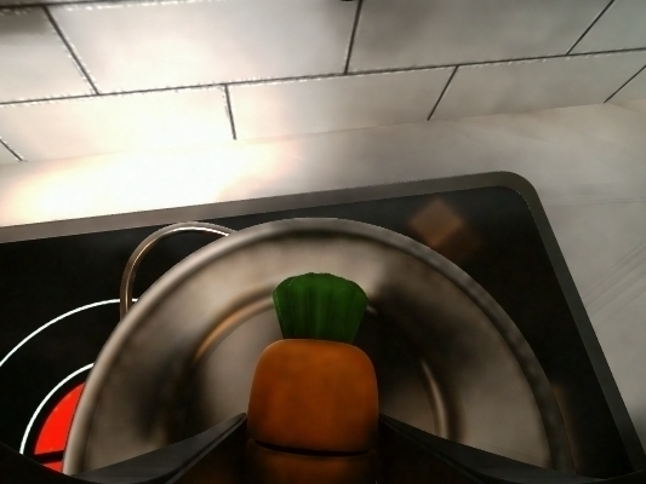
From where this photo was taken, how far away is the surface at (406, 156)? Roughly is fine.
Maybe 19 cm.
From this vantage point, how far off is the surface at (114, 298)? Roughly is fine.
I'd estimate 15 cm.
Quick one: depth of the surface at (244, 27)? Roughly is fine.
I'd say 13 cm.
Is distance camera to the surface at (347, 430) smaller than 5.7 cm?
no
Find the depth of the surface at (440, 246). Roughly is fine.
17 cm.
